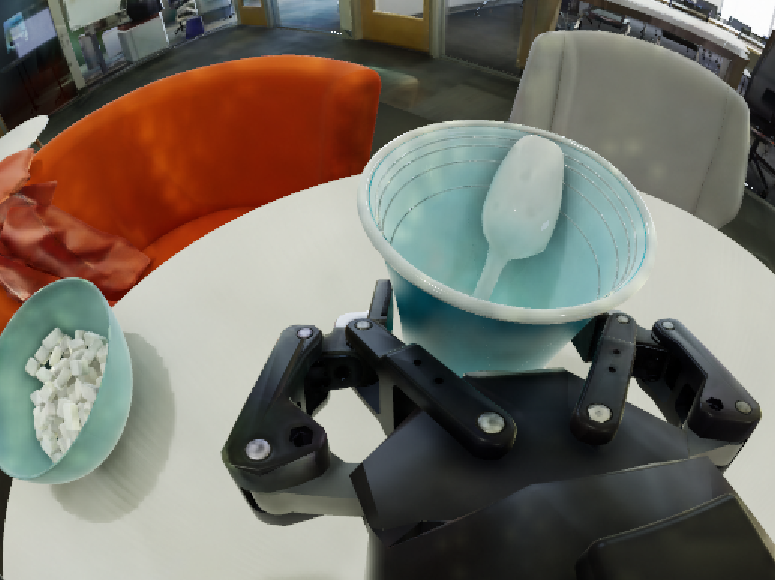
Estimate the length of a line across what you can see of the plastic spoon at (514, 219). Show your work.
True span ≈ 3.0 cm
Edge pixels: (482, 209), (552, 232)
Apparent span = √((552 - 482)² + (232 - 209)²) = 74 px
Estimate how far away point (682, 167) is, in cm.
62.9
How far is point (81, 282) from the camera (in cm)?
21.7
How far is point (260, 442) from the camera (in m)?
0.066
